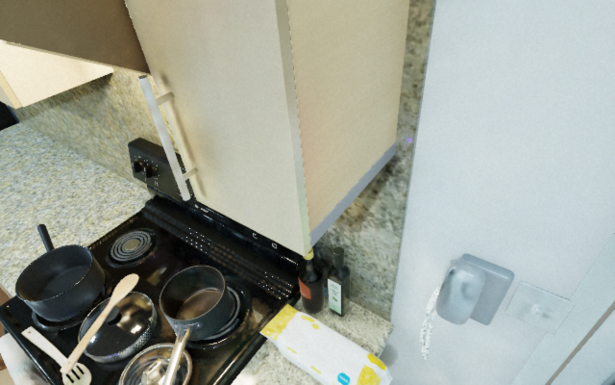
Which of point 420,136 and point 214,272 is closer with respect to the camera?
point 420,136

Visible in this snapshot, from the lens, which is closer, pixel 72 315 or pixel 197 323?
pixel 197 323

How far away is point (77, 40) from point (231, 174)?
0.235 meters

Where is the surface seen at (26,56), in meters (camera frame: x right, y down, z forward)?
(-0.770, -0.373, 0.977)

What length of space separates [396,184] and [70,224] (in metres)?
1.403

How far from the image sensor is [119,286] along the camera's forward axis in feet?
3.446

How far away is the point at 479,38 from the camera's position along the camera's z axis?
0.517 m

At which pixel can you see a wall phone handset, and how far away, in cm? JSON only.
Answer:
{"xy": [464, 297], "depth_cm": 72.8}

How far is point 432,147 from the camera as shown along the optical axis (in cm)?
66.2

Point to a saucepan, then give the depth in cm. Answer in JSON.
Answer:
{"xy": [203, 305], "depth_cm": 106.3}

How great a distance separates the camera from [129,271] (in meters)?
1.204

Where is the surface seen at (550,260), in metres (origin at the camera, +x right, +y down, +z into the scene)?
(0.443, 0.124, 0.651)

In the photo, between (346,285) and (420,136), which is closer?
(420,136)

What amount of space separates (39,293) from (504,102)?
1365mm

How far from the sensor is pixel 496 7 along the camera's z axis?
19.06 inches

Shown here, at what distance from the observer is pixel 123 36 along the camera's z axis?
1.447 ft

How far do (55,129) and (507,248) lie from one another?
220.1 cm

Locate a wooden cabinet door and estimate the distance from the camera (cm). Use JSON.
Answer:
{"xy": [244, 88], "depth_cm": 38.9}

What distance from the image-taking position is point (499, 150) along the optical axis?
592mm

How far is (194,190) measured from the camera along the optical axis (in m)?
0.613

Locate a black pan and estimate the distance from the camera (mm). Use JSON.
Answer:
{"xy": [74, 269], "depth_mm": 1201}

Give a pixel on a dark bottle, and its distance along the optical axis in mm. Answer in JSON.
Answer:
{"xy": [309, 275], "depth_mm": 992}
